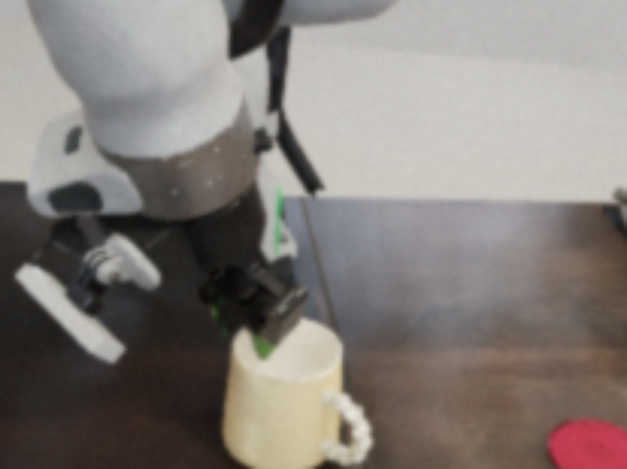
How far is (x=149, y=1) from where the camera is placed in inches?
15.33

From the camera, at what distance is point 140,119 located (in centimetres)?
43.4

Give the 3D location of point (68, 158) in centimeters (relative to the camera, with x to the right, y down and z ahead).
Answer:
(-13.6, -4.1, 48.7)

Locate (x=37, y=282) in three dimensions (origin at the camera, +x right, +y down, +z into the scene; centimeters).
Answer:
(-16.1, 3.0, 50.4)

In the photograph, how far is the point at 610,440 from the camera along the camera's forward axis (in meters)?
0.671

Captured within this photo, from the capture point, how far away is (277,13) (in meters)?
0.454

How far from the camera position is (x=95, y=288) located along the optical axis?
1.632 ft

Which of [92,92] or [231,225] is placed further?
[231,225]

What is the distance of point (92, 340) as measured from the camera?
47.1 cm

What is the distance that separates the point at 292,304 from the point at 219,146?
12.7 cm

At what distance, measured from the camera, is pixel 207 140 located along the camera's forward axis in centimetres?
45.1

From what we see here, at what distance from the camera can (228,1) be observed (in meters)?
0.469

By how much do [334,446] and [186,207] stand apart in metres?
0.236

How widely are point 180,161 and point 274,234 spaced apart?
16.68 inches

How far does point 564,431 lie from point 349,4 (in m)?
0.417

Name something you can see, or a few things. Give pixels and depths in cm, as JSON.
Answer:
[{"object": "beige cup", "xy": [274, 434], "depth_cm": 59.5}, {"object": "red round coaster", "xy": [607, 452], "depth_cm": 65.7}]
